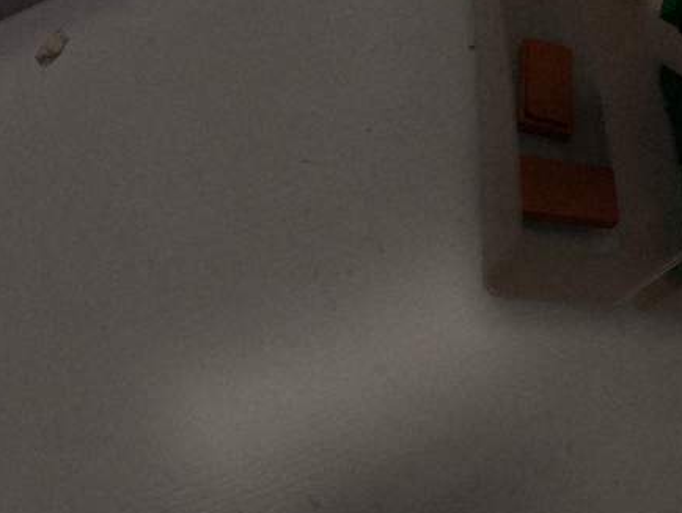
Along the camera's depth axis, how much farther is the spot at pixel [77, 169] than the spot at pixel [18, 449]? 5.4 centimetres
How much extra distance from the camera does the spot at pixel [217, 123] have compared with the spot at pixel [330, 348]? 4.3 centimetres
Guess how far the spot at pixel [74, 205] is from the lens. 27.8 centimetres
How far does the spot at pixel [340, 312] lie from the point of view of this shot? 26.0 centimetres
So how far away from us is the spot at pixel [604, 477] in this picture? 23.1 centimetres
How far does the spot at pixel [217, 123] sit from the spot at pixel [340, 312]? 12.5 centimetres
